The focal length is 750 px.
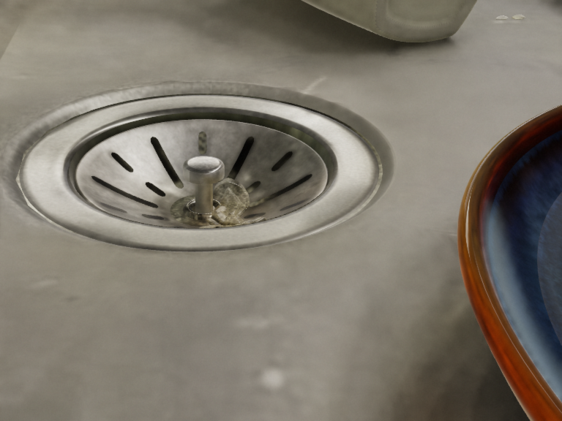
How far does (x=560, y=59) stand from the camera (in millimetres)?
330

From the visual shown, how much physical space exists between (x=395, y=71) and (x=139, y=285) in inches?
7.00

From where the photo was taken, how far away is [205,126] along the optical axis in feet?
0.930

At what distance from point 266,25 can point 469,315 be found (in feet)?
0.754

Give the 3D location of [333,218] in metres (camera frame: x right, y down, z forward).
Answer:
(0.015, 0.002, 0.215)

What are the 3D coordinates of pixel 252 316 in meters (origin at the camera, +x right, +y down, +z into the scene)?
(-0.006, 0.024, 0.167)

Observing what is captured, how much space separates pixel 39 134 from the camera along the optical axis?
0.846 ft

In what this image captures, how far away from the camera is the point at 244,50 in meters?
0.333

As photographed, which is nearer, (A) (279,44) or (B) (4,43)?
(B) (4,43)

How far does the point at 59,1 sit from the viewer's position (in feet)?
1.255

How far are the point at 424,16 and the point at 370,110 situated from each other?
8.3cm

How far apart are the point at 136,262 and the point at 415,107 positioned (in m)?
0.138

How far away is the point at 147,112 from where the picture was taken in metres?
0.281

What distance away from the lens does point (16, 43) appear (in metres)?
0.317

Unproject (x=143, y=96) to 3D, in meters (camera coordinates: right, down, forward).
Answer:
(-0.053, -0.044, 0.292)

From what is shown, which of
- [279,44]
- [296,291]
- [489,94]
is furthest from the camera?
[279,44]

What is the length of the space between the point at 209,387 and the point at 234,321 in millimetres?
22

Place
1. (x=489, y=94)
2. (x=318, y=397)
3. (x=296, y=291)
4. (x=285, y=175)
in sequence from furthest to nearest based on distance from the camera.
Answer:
1. (x=489, y=94)
2. (x=285, y=175)
3. (x=296, y=291)
4. (x=318, y=397)

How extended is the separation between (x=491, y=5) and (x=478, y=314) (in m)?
0.330

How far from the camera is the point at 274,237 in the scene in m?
0.205

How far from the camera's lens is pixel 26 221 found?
0.201 metres

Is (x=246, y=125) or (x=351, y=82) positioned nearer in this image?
(x=246, y=125)

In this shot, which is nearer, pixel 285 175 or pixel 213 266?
pixel 213 266
